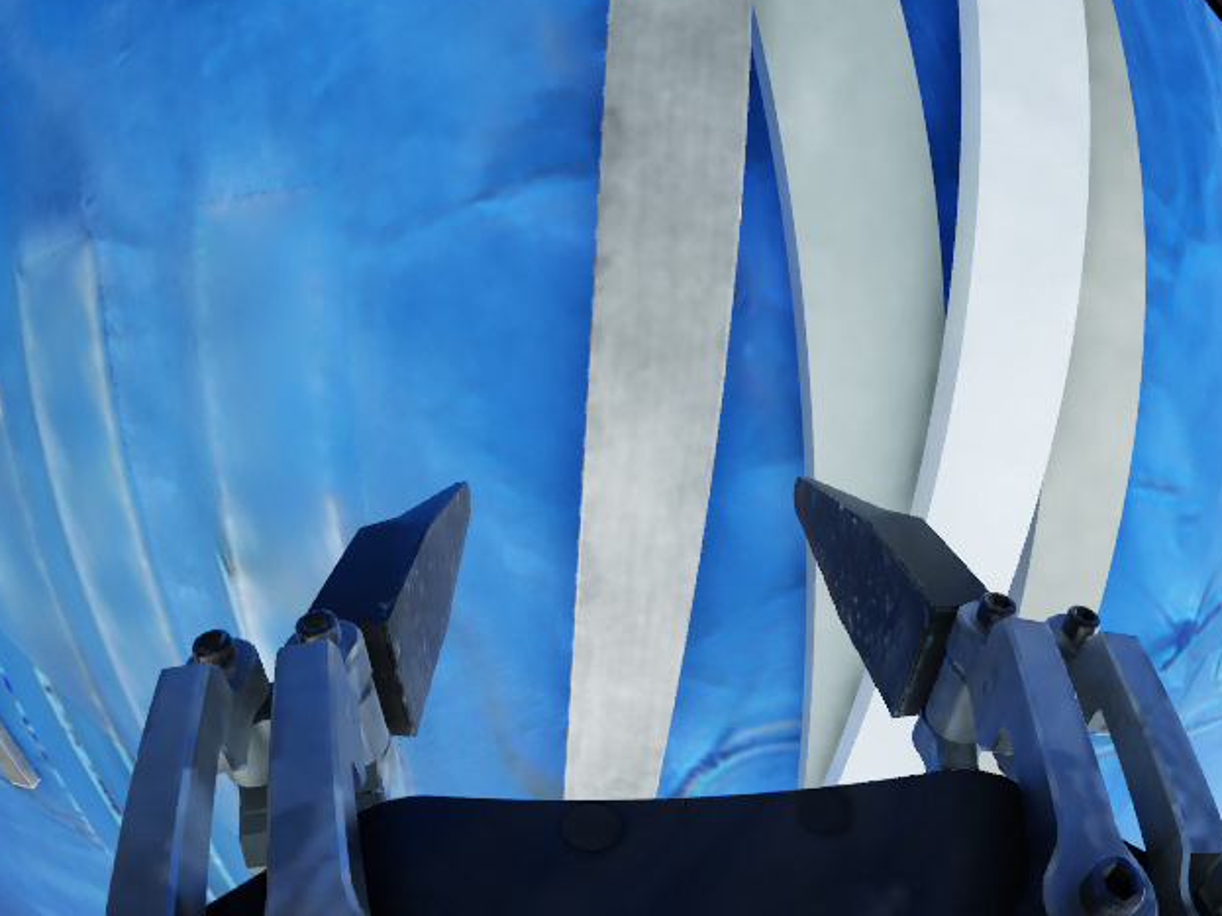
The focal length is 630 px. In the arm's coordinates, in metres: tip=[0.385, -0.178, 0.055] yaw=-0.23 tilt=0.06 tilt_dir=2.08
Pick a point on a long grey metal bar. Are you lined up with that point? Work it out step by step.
Long grey metal bar: pixel (691, 118)
Going straight down, the gripper lands at: (628, 426)
Offset right in the image ≈ 0.018 m
Offset up in the image ≈ 0.086 m
Image right, in the arm's axes = (cos(yaw), sin(yaw)) = (cos(-0.23), sin(-0.23)) = (0.974, -0.228)
Image up, in the arm's axes = (-sin(yaw), cos(yaw)) = (0.228, 0.974)
Move = offset right * image right + offset up * image up = 0.018 * (0.974, -0.228) + 0.086 * (0.228, 0.974) = (0.037, 0.080) m
Target = tip + move = (0.385, -0.178) + (0.037, 0.080) = (0.422, -0.098) m
Length of the move = sqrt(0.037^2 + 0.080^2) = 0.088 m
Lined up (within 0.02 m)? 0.088 >= 0.02, so no
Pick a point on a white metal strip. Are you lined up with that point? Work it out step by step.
White metal strip: pixel (1036, 134)
Going straight down, the gripper lands at: (628, 426)
Offset right in the image ≈ 0.123 m
Offset up in the image ≈ 0.099 m
Image right, in the arm's axes = (cos(yaw), sin(yaw)) = (cos(-0.23), sin(-0.23)) = (0.974, -0.228)
Image up, in the arm's axes = (-sin(yaw), cos(yaw)) = (0.228, 0.974)
Move = offset right * image right + offset up * image up = 0.123 * (0.974, -0.228) + 0.099 * (0.228, 0.974) = (0.142, 0.068) m
Target = tip + move = (0.385, -0.178) + (0.142, 0.068) = (0.527, -0.110) m
Length of the move = sqrt(0.142^2 + 0.068^2) = 0.157 m
Lined up (within 0.02 m)? 0.157 >= 0.02, so no
